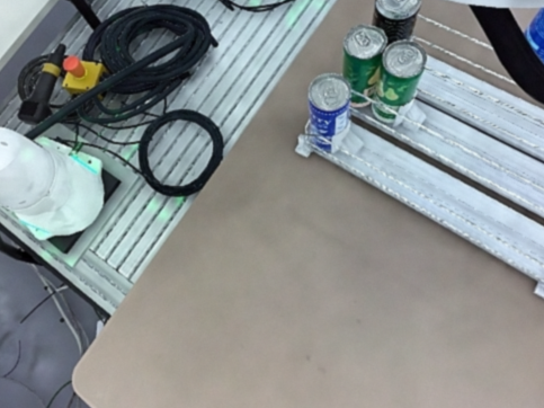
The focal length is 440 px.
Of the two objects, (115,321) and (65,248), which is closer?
(115,321)

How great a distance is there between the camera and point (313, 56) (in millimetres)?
711

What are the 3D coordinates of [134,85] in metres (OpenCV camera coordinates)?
(-0.274, -0.237, 0.852)

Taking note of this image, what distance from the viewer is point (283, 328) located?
60.8 cm

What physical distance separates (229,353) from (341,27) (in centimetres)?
53.4

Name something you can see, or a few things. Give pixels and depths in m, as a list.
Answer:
- green can (403, 76): 0.530 m
- white can rack (360, 145): 0.643 m
- blue can (324, 90): 0.539 m
- emergency stop switch (73, 82): 0.866 m

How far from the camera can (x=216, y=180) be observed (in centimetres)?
67.4

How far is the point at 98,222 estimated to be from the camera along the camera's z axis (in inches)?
32.27

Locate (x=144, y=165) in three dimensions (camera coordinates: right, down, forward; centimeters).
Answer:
(-24.8, -7.6, 84.2)

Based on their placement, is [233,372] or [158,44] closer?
[233,372]

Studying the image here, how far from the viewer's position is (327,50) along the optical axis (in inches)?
28.00

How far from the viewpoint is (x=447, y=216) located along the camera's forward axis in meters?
0.613

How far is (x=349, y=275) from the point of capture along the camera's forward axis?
616mm

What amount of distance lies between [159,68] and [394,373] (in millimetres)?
663

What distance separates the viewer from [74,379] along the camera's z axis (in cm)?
62.1

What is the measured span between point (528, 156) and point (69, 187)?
2.309 ft

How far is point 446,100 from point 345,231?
0.244m

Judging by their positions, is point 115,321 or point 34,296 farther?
point 34,296
